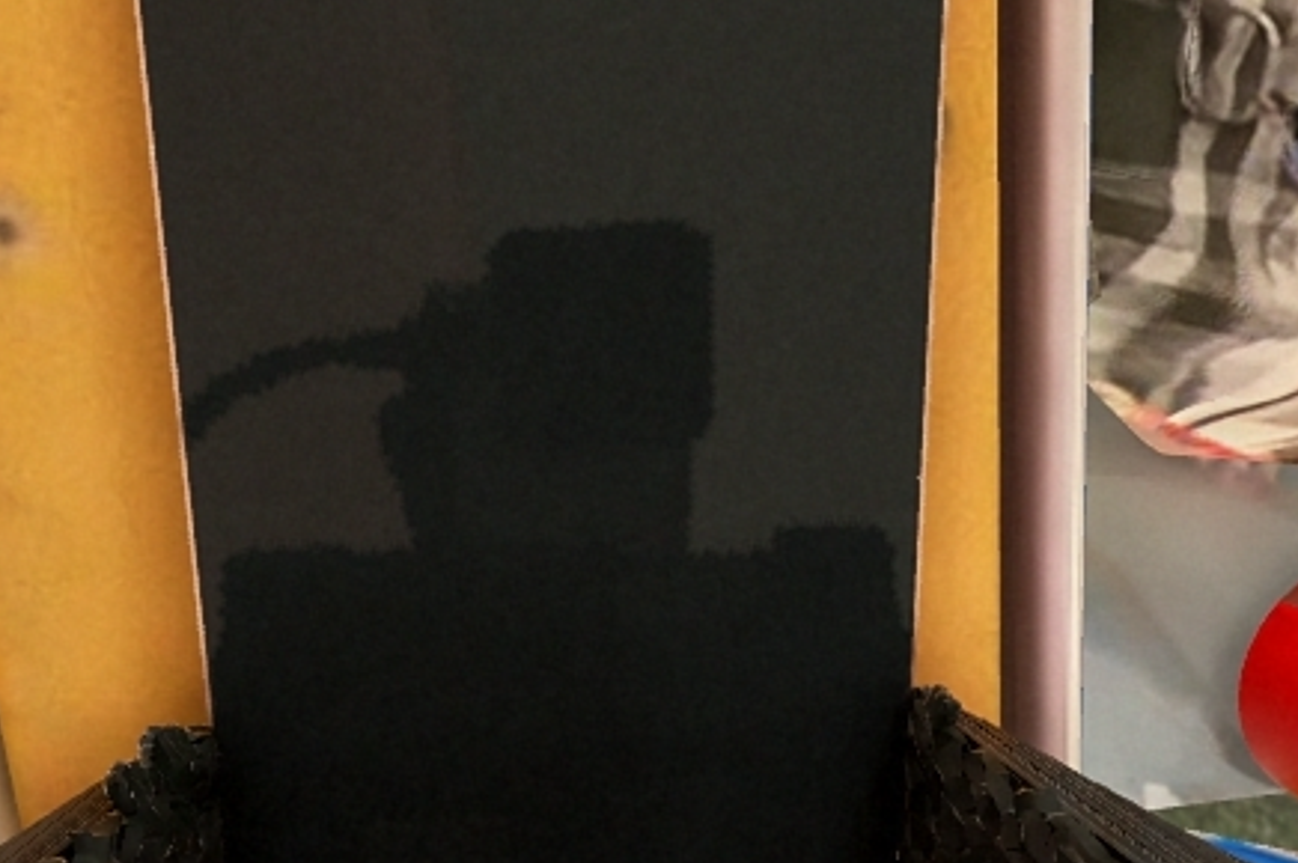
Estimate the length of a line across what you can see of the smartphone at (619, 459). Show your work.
Real span ≈ 7.2 cm
Edge pixels: (181, 459), (925, 459)
Span in the image = 925 − 181 = 744 px
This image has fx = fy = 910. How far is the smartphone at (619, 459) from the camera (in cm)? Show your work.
Depth = focal length × real span ÷ span in the image = 910 × 7.2 ÷ 744 = 8.8 cm
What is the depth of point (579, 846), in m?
0.097
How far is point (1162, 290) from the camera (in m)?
0.190
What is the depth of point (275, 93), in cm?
8.2
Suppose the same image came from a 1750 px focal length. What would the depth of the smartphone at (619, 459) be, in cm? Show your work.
Depth = focal length × real span ÷ span in the image = 1750 × 7.2 ÷ 744 = 16.9 cm
